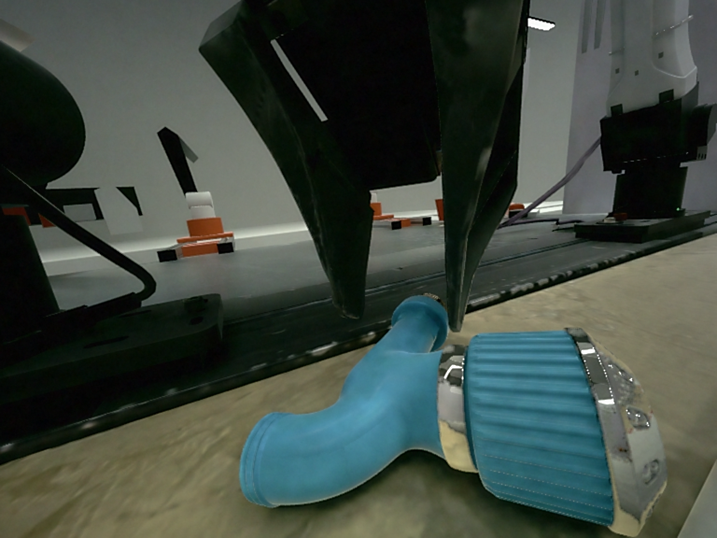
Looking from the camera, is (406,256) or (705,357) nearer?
(705,357)

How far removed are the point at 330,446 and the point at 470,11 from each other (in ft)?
0.35

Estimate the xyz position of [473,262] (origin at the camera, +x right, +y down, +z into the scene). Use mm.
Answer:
(51, -3, 118)

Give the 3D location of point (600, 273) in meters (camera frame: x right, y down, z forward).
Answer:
(0.205, 0.004, 0.225)

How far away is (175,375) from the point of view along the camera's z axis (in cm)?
12.2

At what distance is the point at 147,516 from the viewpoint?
0.227 feet

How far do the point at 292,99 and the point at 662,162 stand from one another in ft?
1.48

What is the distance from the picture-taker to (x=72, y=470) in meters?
0.09

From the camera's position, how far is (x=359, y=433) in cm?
6.3

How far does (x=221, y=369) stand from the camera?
125 millimetres

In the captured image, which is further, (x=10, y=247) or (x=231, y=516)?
(x=10, y=247)

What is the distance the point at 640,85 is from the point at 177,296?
53.1 centimetres

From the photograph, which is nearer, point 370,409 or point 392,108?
point 370,409

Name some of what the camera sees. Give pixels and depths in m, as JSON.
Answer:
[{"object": "blue water faucet", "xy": [553, 399], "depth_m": 0.051}]

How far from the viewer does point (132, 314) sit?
0.514 feet

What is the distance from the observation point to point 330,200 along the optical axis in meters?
0.12

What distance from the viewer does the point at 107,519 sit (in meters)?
0.07

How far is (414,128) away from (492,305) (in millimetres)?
132
